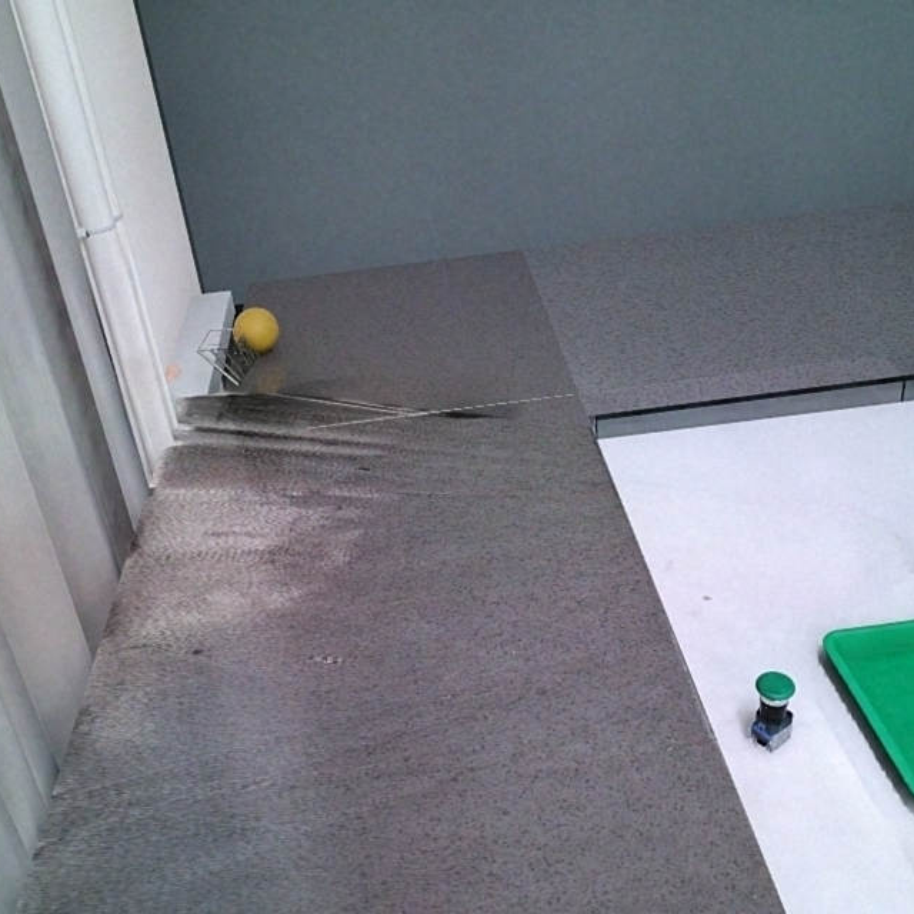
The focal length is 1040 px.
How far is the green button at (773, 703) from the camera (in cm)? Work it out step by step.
True size ≈ 7.7 cm
Opposite edges: (767, 745), (779, 672)
Size in pixels = √((779 - 767)² + (745 - 672)²) = 74 px
Depth = focal length · true size / size in pixels = 1040 · 7.7 / 74 = 108.2 cm
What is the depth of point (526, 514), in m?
1.282
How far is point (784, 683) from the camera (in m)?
1.026
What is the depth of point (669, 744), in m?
0.951
